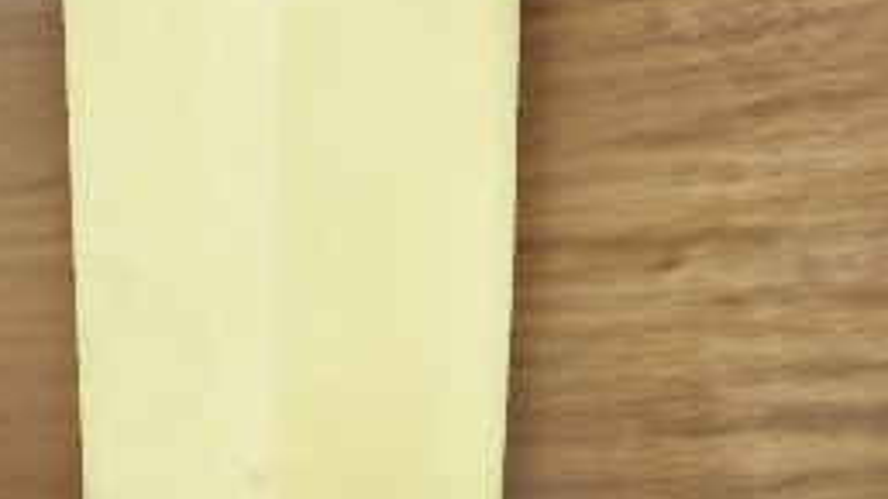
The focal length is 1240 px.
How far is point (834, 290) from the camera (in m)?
0.183
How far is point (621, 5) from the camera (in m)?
0.172
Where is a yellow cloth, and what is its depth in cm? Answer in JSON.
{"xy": [308, 442], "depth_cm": 18.5}
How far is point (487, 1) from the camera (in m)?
0.167
